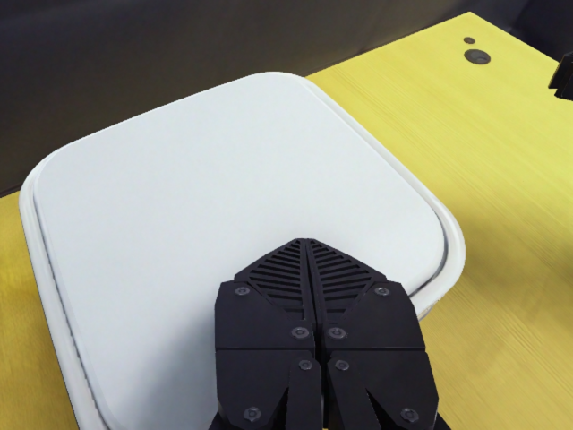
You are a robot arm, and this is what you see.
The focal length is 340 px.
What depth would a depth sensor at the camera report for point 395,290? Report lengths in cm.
Roughly 10.8 cm.
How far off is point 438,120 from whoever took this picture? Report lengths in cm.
Roughly 67.1 cm.
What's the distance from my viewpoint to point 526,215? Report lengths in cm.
Roughly 55.3 cm.
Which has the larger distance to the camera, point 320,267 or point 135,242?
Point 135,242.
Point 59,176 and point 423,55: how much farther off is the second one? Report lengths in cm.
Roughly 58.0 cm.
